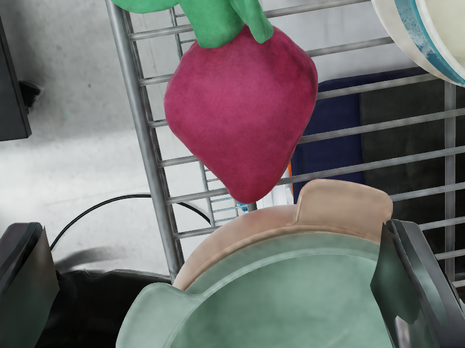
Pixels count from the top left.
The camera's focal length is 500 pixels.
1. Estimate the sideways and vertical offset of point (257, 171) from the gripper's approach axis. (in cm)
1.4 cm right; 2.3 cm down
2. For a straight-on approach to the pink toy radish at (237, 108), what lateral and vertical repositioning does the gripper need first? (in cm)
0.6 cm right; 0.5 cm up
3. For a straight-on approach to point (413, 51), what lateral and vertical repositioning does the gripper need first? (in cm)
7.6 cm right; 2.0 cm up
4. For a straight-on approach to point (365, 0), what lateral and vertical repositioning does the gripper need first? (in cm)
6.3 cm right; 3.4 cm up
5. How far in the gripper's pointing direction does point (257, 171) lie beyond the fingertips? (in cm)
Approx. 7.0 cm
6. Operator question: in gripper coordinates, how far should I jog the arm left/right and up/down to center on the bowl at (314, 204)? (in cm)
3.6 cm right; 3.1 cm down
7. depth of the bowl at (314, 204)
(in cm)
Approx. 19.4 cm
